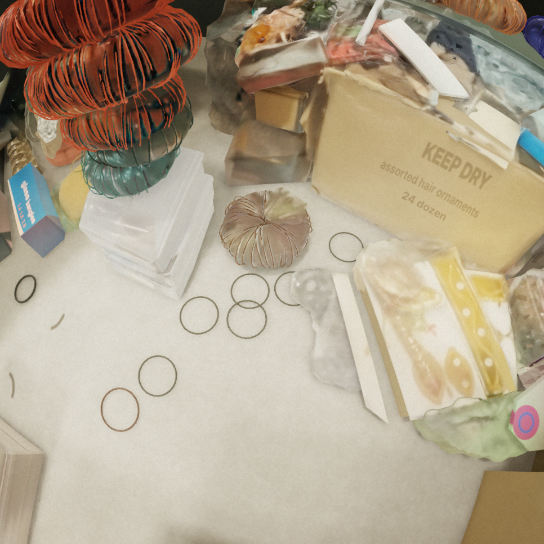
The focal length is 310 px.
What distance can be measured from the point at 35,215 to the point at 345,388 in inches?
22.09

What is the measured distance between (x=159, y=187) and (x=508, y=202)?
438 mm

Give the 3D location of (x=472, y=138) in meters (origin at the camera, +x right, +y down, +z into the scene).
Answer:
(0.215, -0.151, 0.273)

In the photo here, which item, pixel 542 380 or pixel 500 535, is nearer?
pixel 500 535

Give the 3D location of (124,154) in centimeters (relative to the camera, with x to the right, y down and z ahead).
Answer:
(-15.8, -12.7, 29.6)

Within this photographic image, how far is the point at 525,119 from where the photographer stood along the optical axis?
0.250 m

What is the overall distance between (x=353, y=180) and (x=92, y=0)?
40.3cm

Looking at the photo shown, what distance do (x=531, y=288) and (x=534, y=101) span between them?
0.852 ft

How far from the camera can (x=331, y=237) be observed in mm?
481

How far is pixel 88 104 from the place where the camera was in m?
0.197

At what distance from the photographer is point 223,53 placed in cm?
44.9

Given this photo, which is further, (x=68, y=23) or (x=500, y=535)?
(x=500, y=535)

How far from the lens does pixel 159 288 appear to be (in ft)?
1.377

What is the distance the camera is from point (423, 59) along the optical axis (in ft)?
0.961

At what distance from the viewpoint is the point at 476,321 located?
13.77 inches

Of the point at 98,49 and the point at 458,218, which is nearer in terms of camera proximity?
the point at 98,49

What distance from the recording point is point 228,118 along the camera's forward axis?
589 mm
